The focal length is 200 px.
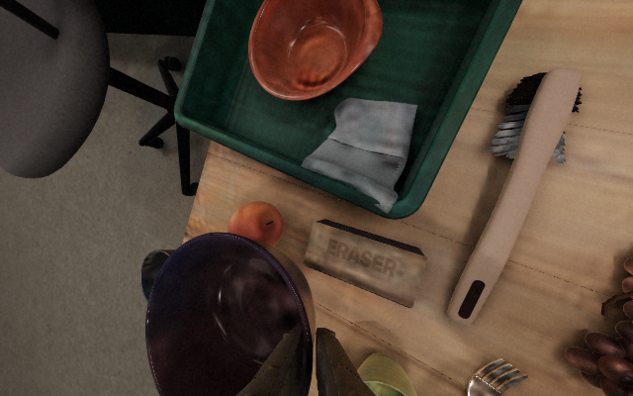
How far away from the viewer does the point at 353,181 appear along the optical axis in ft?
0.62

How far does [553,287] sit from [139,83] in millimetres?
1043

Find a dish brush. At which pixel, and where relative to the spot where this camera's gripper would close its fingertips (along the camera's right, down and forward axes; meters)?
(562, 97), offset (0.223, -0.189, 0.036)

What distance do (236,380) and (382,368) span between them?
0.484 feet

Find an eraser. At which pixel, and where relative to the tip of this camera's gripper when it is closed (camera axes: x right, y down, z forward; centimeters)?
(328, 254), offset (1.9, -3.2, 9.5)

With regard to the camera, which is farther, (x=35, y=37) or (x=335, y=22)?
(x=35, y=37)

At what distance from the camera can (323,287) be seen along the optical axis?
11.04 inches

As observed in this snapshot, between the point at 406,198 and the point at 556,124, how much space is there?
0.15 metres

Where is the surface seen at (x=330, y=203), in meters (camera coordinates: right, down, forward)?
(0.020, 0.008, 0.279)

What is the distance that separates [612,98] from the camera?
0.19 metres

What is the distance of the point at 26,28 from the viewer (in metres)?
0.43

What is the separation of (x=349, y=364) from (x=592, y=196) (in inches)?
11.05

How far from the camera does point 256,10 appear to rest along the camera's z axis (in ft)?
1.01

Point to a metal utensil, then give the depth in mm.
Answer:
(475, 387), 218 mm

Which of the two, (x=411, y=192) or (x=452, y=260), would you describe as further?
(x=452, y=260)

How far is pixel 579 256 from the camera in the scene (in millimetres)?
195

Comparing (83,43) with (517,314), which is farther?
(83,43)

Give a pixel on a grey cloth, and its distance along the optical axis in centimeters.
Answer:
(349, 155), 24.3 centimeters

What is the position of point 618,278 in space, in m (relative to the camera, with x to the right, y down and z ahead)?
(0.283, 0.075, 0.186)

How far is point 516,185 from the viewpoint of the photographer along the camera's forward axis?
0.19m

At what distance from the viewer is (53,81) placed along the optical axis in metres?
0.38
